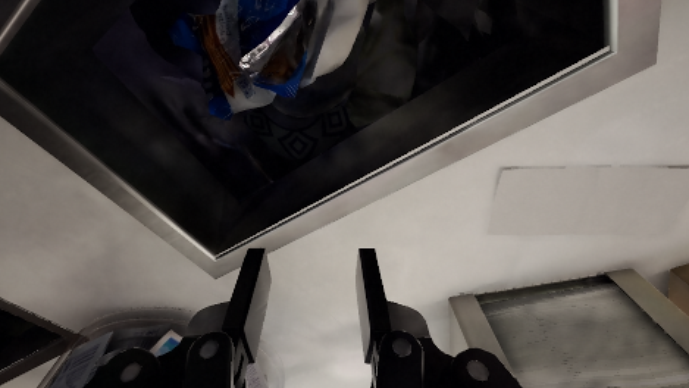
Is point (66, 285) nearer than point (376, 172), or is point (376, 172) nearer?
point (376, 172)

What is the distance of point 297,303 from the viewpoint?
239 millimetres

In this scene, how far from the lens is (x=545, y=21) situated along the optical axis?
0.181 meters

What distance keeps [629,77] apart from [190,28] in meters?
0.322

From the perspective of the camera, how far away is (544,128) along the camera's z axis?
165mm

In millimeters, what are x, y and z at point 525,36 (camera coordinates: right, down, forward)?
(115, -99, 204)

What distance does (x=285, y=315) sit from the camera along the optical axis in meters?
0.248

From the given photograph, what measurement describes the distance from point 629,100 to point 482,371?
0.547 ft

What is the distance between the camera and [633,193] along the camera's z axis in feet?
0.622

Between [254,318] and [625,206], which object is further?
[625,206]

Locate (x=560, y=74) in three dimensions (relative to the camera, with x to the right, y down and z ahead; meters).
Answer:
(0.102, -0.055, 0.151)

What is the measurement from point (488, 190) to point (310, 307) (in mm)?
170

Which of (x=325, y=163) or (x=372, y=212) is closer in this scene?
(x=372, y=212)

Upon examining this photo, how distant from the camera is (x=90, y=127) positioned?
166 mm

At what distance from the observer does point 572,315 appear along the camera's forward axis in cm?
21.3

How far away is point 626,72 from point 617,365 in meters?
0.172

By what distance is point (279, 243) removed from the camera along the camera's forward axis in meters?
0.199
